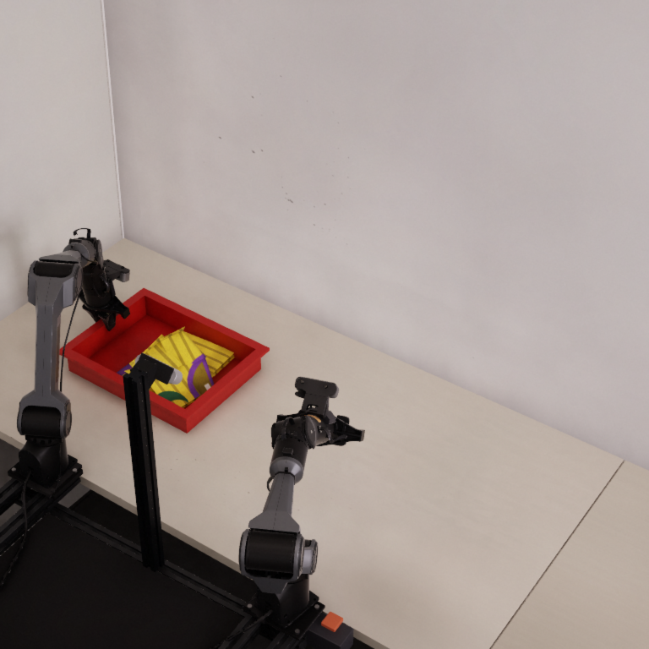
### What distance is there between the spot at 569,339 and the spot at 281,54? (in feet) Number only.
2.7

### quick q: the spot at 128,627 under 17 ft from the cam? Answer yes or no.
Yes.

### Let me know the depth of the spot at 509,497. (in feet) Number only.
8.6

